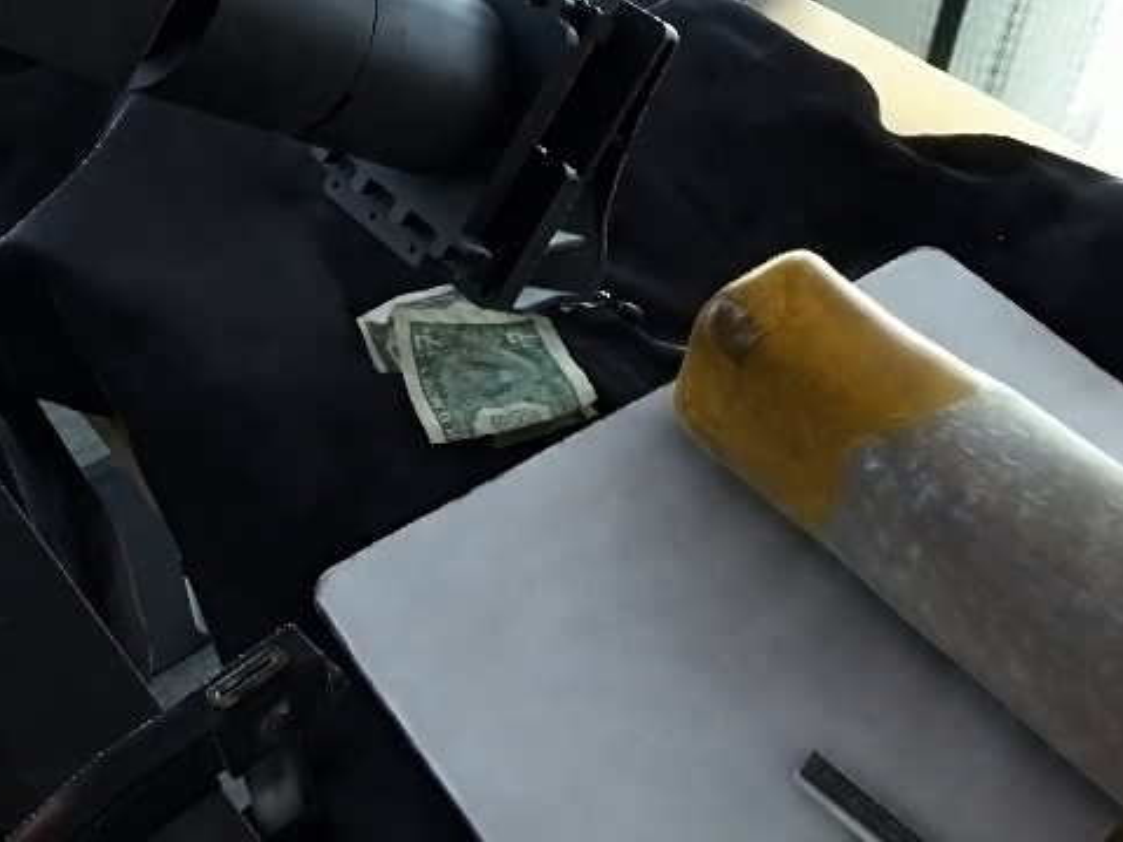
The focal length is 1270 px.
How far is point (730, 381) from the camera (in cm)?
40.9
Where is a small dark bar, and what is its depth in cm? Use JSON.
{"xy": [831, 786], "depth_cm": 35.5}
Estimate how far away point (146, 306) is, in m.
0.460
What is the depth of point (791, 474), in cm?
40.4
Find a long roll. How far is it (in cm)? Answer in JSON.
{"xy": [1030, 531], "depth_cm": 35.7}
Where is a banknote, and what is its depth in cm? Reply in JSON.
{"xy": [507, 390], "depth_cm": 46.8}
